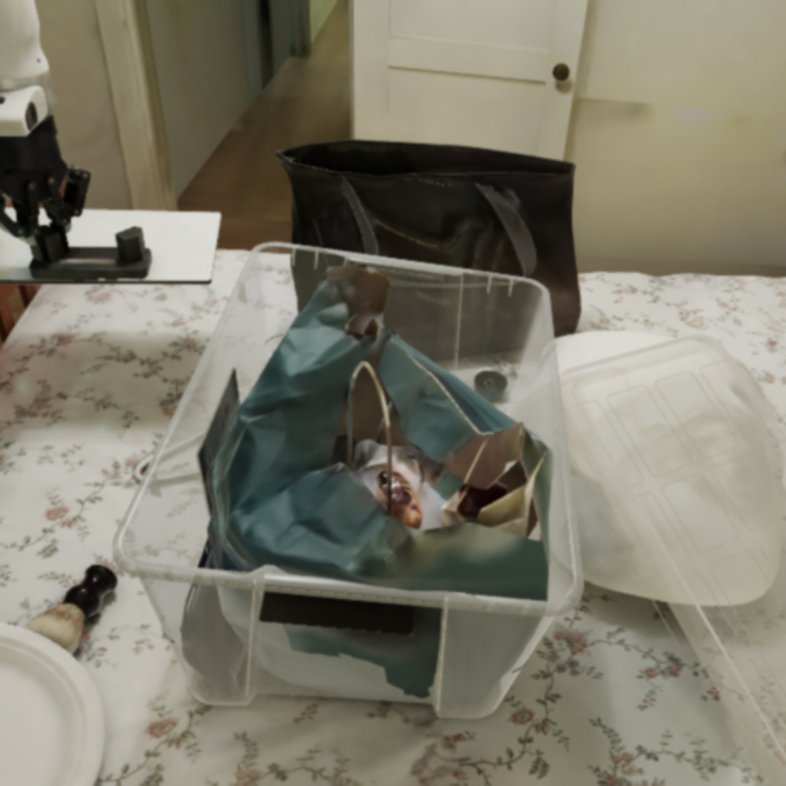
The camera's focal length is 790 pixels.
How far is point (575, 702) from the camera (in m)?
0.86
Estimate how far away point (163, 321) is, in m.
1.31
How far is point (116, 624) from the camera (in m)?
0.86
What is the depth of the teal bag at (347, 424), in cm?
72.4
